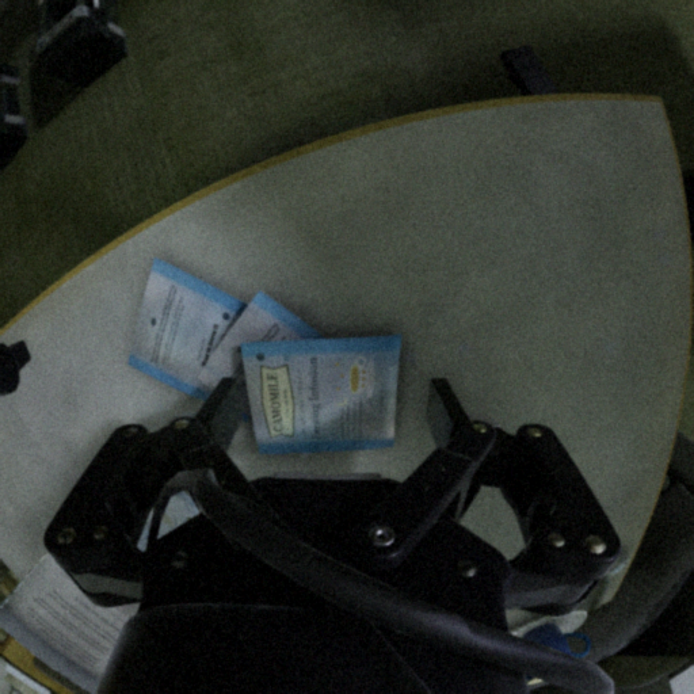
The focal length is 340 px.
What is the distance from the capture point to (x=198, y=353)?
16.4 centimetres

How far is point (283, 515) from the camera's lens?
0.074 metres

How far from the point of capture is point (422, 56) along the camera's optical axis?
459 mm

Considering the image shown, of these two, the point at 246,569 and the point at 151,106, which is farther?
the point at 151,106

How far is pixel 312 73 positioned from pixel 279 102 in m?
0.081

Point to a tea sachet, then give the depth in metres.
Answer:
[311, 412], 0.169 metres

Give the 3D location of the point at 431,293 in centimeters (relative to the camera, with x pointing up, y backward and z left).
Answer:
(2.5, -15.4, -3.9)

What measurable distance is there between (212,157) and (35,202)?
53.3cm

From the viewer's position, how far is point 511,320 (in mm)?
157

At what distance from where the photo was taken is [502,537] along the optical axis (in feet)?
0.696

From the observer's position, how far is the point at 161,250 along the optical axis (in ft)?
0.494

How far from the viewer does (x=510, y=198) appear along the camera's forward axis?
5.40 inches

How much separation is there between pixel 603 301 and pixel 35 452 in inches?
17.51

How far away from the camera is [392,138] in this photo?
0.430ft

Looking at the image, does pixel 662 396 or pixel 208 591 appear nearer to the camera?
pixel 208 591

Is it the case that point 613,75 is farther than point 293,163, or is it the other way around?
point 613,75

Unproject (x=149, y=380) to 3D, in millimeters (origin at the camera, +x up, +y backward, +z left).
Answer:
(-19, -176, 115)

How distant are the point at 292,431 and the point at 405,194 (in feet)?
0.423
